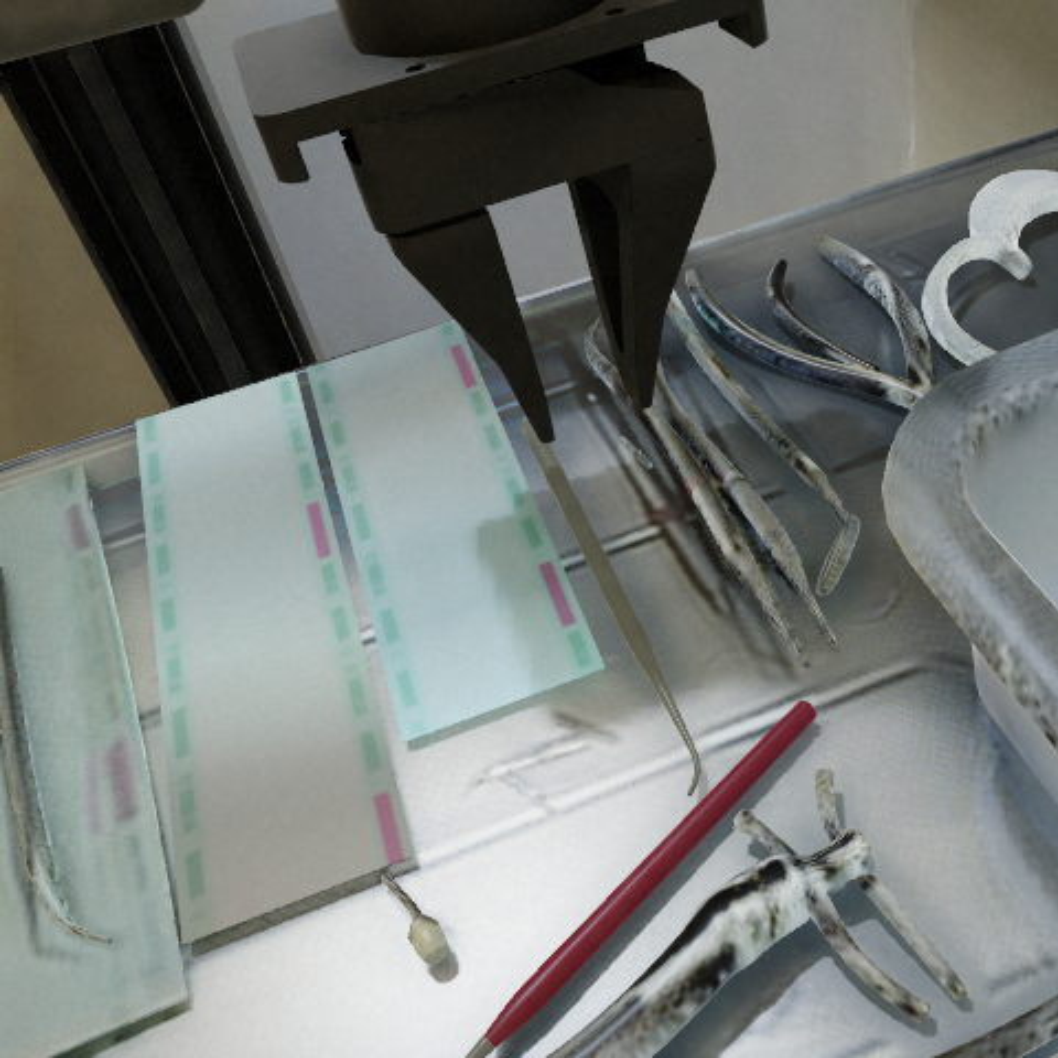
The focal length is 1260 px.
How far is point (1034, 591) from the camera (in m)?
0.21
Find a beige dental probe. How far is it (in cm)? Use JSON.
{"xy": [642, 644], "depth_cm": 29.8}
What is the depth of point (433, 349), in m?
0.39
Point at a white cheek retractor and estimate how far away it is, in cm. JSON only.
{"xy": [1019, 197], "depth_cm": 40.0}
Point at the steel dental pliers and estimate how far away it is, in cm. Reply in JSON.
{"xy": [794, 362], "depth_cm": 36.4}
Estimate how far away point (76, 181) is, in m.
0.72
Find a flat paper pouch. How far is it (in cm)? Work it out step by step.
Location: (444, 477)
Opposite edges: (355, 555), (531, 490)
Apparent size = √((531 - 355)² + (555 - 490)²) = 188 px
Physical size ≈ 5.0 cm
Distance from the camera = focal length · physical size / apparent size = 1260 · 5.0 / 188 = 33.5 cm
